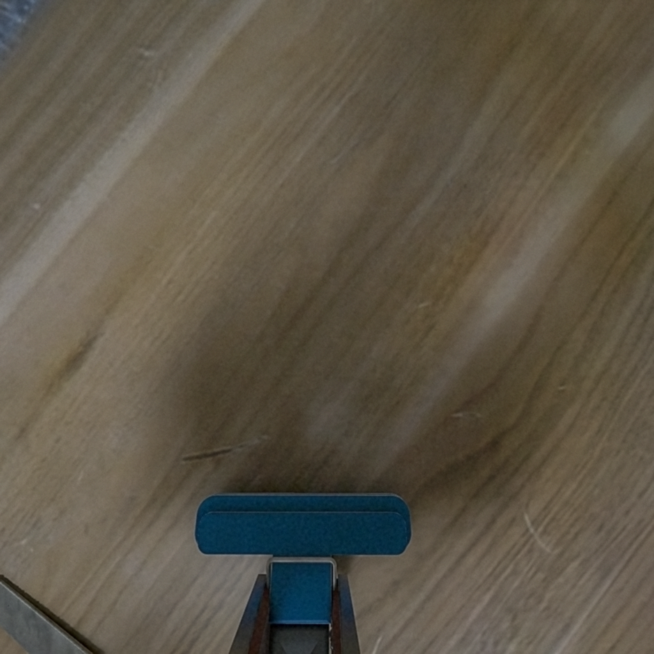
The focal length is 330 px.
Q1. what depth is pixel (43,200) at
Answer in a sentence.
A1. The camera depth at pixel (43,200) is 15.2 cm.

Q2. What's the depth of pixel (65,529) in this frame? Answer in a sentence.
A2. The camera is separated from pixel (65,529) by 14.6 cm.

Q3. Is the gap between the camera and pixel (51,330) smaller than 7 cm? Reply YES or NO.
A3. NO

